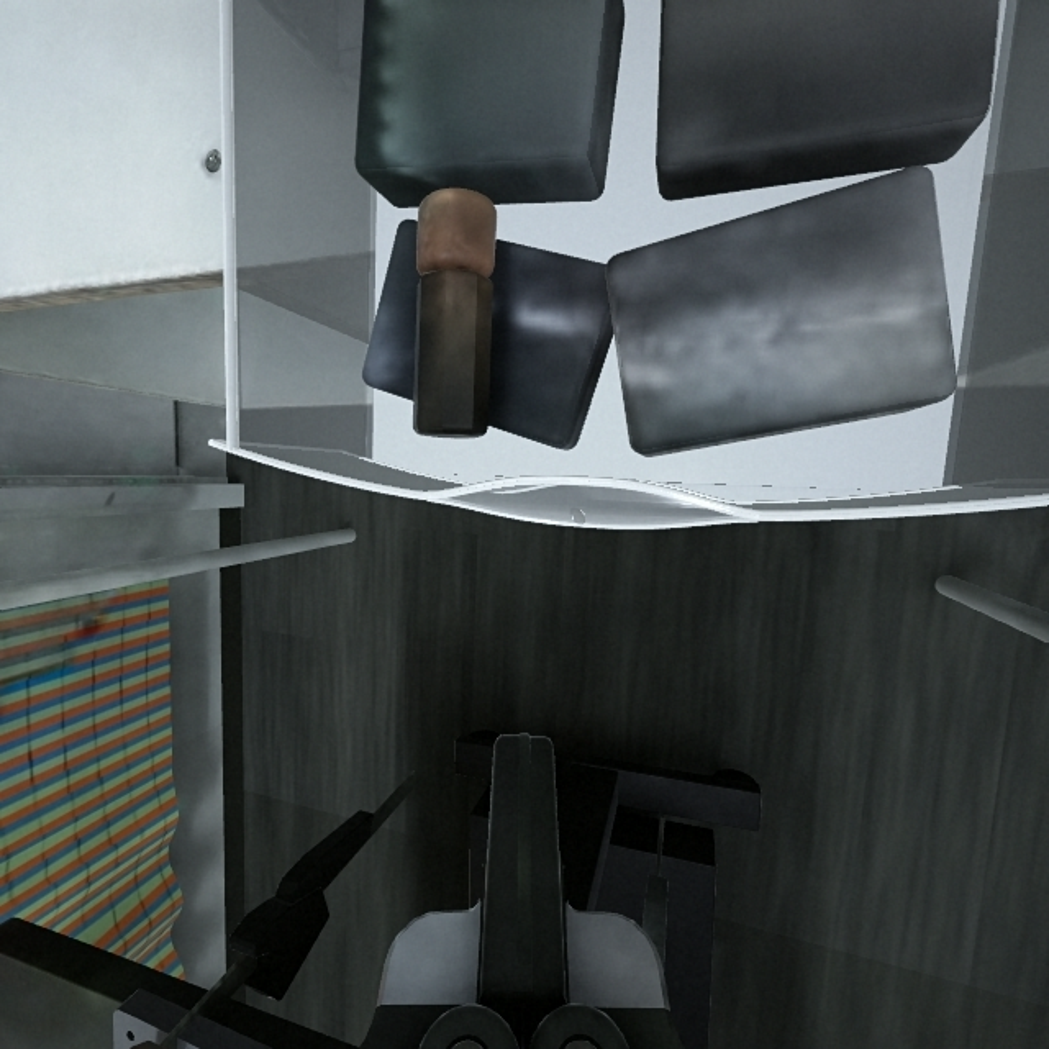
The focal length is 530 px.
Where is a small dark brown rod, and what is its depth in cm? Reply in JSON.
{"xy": [445, 235], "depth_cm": 10.0}
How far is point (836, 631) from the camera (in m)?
0.887
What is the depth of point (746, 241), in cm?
9.6
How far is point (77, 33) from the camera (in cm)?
18.0
